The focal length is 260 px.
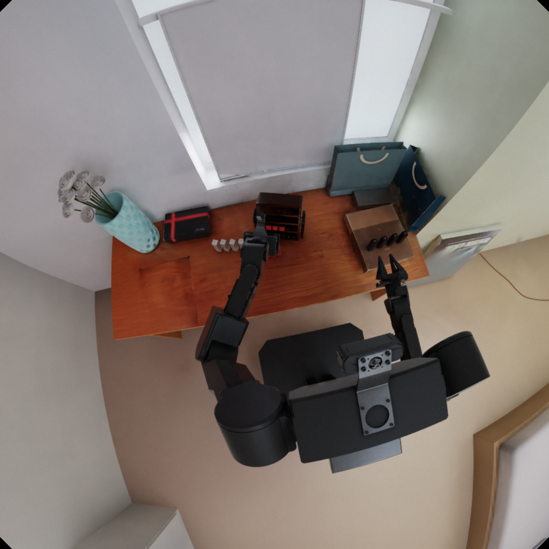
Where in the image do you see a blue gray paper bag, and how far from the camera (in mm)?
[384,158], 885 mm

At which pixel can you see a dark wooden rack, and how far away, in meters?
(277, 203), 0.894 meters

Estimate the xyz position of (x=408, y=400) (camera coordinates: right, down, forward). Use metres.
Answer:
(0.214, 0.201, 0.348)

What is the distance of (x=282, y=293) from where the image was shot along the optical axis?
3.307 feet

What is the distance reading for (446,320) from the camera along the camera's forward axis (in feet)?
5.334

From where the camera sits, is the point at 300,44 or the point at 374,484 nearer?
the point at 300,44

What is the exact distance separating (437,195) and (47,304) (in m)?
2.241

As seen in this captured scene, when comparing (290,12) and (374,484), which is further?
(374,484)

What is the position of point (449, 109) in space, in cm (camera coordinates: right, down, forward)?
(56.7, -53.4, 59.6)

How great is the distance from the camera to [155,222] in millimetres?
1135

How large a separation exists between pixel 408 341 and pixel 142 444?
1938 millimetres

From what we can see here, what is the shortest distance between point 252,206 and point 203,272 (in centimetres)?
35.6

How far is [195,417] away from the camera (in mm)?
1561

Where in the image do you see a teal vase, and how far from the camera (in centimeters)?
(120, 210), 80.0 centimeters

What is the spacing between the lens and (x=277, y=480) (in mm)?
1408

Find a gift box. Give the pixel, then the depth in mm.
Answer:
(181, 229), 1055 mm

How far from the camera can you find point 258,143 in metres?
0.844

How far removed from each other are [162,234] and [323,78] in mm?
916

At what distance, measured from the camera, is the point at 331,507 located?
131.2cm

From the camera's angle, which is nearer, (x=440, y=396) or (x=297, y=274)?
(x=440, y=396)

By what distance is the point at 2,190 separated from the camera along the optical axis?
1.924 feet
